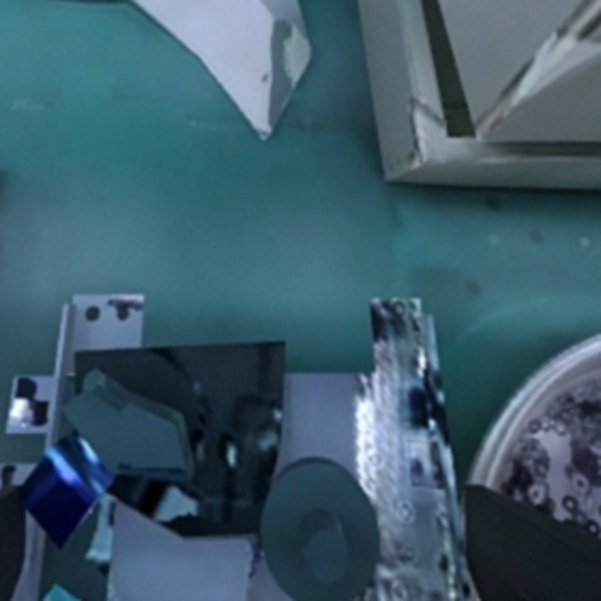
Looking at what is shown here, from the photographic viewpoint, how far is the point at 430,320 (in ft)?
0.348

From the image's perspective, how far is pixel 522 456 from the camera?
0.152 m

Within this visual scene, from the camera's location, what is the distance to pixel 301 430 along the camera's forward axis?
0.107m

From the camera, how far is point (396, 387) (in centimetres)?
10.9

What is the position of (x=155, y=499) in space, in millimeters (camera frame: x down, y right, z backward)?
(32, -30, -100)

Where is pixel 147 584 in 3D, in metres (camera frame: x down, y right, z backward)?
(0.045, -0.031, -0.101)

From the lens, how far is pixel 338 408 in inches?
4.23

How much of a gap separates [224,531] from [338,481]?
0.023 metres

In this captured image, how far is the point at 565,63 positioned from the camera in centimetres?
6.5

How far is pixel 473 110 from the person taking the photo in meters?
0.100

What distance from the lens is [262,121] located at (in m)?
0.141

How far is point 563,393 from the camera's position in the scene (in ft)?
0.507

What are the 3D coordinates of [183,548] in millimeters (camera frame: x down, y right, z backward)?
(39, -24, -102)
